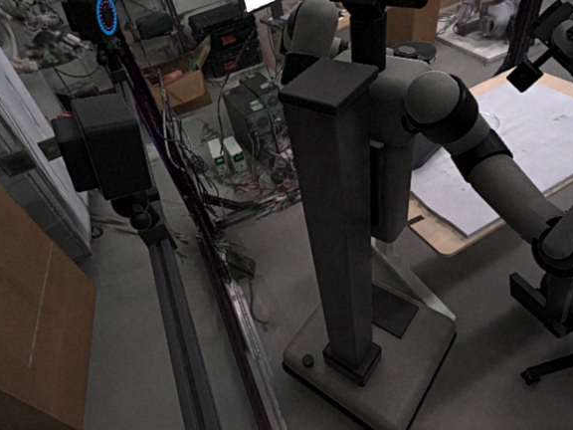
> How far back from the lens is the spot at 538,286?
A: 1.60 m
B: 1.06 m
A
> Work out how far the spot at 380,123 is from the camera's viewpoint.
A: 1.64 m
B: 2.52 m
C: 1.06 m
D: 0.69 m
D
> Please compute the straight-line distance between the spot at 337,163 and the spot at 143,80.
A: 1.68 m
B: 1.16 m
B
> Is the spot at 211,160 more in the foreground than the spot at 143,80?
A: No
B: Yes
A
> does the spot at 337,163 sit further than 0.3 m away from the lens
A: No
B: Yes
B
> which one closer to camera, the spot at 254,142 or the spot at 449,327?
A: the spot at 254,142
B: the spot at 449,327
B
